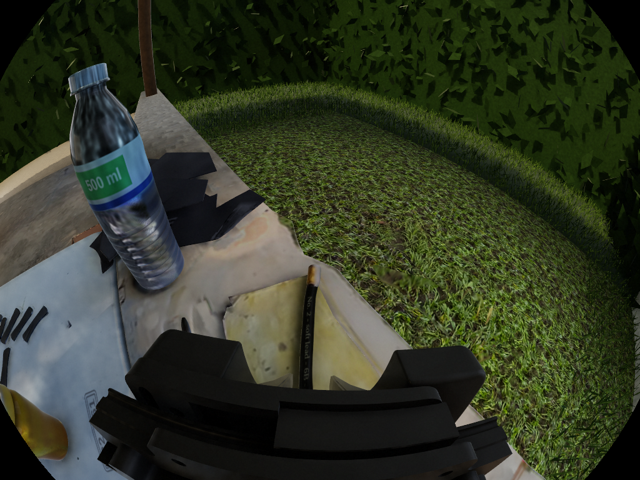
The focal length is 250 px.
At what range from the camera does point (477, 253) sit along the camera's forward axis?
1.380 metres

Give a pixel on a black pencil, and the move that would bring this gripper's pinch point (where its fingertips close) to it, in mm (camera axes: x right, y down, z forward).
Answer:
(315, 275), offset (1, -59, 72)

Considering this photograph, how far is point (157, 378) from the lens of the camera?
1.25 inches

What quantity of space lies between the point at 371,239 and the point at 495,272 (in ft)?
2.758

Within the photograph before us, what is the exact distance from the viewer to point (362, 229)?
1.490 meters

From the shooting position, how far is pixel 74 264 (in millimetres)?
227

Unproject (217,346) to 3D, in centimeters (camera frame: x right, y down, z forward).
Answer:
(-2.1, 2.2, 4.4)

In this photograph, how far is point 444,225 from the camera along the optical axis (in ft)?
5.165

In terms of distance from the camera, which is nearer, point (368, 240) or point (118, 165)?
point (118, 165)

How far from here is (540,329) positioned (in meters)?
0.942

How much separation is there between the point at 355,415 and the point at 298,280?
0.630 feet

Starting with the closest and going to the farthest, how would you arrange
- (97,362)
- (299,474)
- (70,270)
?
(299,474)
(97,362)
(70,270)

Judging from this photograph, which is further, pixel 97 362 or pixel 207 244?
pixel 207 244

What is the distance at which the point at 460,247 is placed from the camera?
1.412 metres

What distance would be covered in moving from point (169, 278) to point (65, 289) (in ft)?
0.632

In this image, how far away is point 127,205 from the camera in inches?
5.58

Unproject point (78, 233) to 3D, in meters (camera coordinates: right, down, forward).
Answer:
(-1.590, -0.043, 1.064)
